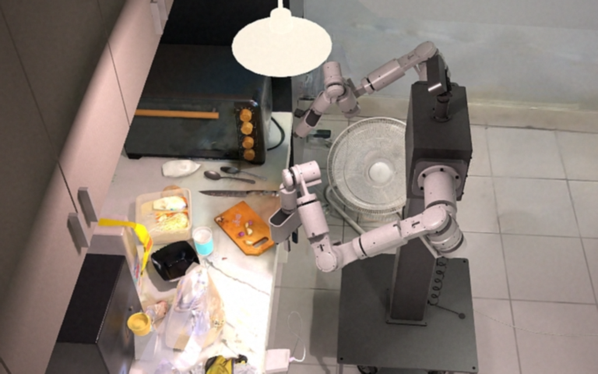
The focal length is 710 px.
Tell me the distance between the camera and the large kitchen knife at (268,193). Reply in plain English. It's about 2.65 m away.
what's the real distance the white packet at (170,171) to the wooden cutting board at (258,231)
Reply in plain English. That's roughly 0.45 m.
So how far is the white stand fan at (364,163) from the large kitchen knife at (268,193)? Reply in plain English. ~0.88 m
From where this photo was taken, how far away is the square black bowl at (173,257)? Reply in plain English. The depth is 2.45 m.
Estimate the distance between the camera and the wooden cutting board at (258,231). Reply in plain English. Roughly 2.53 m.
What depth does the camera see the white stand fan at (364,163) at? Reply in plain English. It's about 3.41 m away.
